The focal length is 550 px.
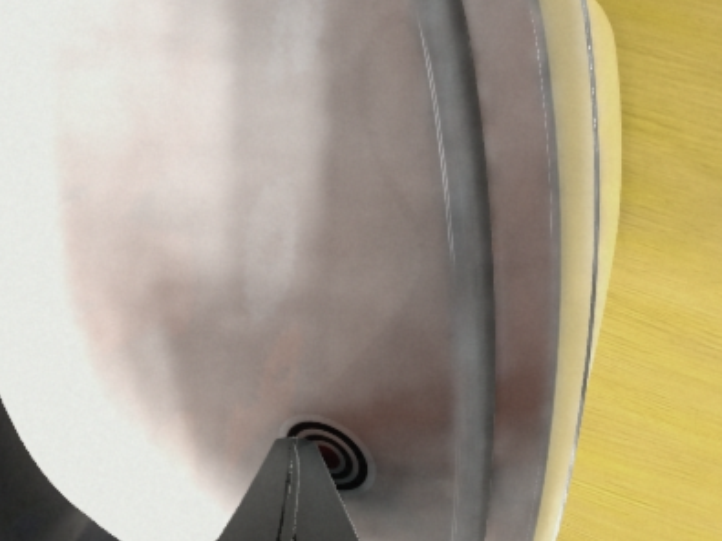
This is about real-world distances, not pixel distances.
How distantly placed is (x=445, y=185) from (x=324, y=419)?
0.147 feet

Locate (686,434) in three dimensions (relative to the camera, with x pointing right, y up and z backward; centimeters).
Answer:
(24.6, -12.3, -35.3)

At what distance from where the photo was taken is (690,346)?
0.331 meters

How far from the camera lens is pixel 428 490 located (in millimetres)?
86

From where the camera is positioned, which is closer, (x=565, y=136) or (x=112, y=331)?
(x=565, y=136)

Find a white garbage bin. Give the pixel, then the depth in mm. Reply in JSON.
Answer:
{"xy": [324, 134], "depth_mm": 68}

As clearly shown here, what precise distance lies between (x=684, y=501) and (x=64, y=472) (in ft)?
1.440

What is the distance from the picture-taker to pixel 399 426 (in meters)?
0.083

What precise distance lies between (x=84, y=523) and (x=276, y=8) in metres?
0.885

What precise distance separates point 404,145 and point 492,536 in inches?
2.67

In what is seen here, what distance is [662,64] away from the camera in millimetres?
276

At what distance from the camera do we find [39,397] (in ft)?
0.495

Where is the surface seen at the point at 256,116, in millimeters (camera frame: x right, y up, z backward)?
(-14, 21, -71)

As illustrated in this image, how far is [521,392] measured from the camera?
0.240ft

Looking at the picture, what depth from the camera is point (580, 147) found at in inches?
3.03

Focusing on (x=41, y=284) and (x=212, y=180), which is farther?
(x=41, y=284)

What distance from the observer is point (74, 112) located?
88mm

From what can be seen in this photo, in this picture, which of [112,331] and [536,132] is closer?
[536,132]
